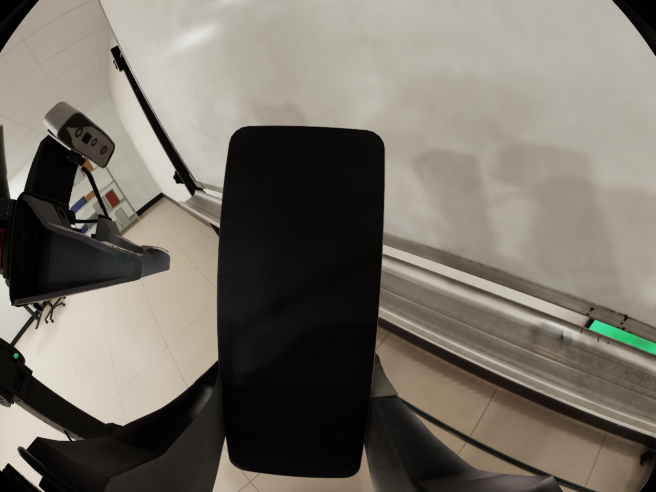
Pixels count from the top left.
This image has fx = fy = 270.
Work out how far the eraser at (292, 207) is from pixel (294, 295). roughly 25mm
Work out how far pixel (206, 156) is from pixel (602, 296). roughly 679mm
Work out how far pixel (423, 5) is from pixel (445, 225). roughly 180mm
Work out how far pixel (365, 106) is from pixel (246, 254). roughly 177mm
What's the range from the camera to the eraser at (292, 207)? roughly 78mm
What's the camera's distance to pixel (423, 5)? roughly 110mm
What is the depth value of pixel (602, 296)? roughly 140mm
Does pixel (206, 156) appear closer to the camera than pixel (445, 225) in this picture? Answer yes or no. no
